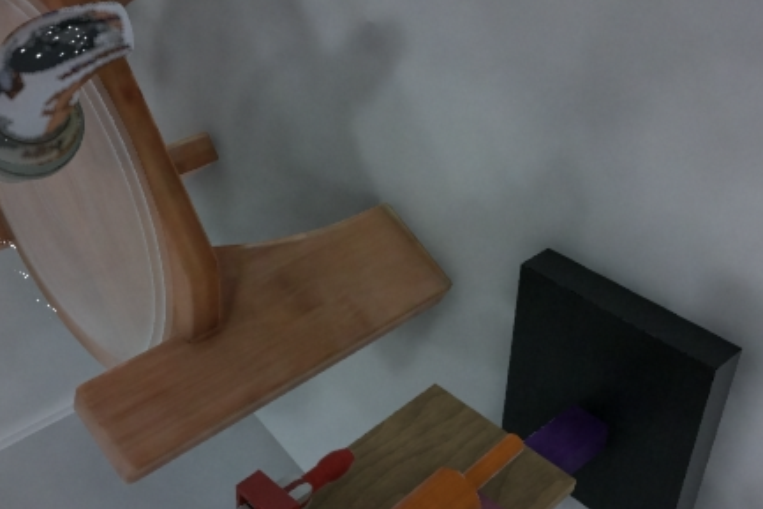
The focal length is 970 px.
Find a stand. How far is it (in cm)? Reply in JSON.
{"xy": [585, 356], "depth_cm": 30.6}
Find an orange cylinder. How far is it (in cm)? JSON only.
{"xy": [429, 506], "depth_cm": 23.9}
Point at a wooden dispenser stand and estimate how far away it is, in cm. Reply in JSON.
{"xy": [300, 291], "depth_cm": 34.1}
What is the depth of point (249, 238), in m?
0.47
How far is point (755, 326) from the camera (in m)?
0.27
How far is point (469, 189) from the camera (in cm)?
33.8
